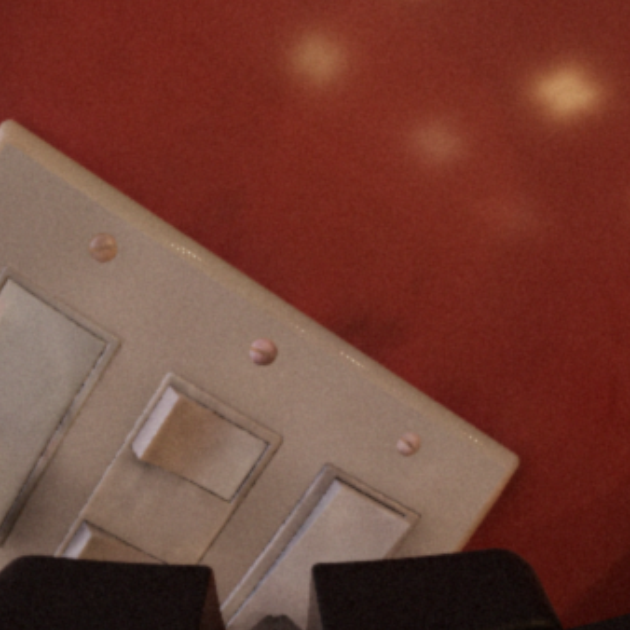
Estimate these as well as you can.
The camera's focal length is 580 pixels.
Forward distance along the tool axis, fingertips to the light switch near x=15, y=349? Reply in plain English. Around 1.2 cm to go.
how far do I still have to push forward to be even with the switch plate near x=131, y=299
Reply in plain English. 2.1 cm or so.
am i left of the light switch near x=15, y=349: No.
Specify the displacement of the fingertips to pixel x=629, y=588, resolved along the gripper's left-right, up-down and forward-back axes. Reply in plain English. 14.1 cm to the right, 3.8 cm down and 2.9 cm forward to reach pixel x=629, y=588.
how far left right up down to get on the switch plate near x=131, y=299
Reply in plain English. Jog 3.4 cm to the left and 8.7 cm up.
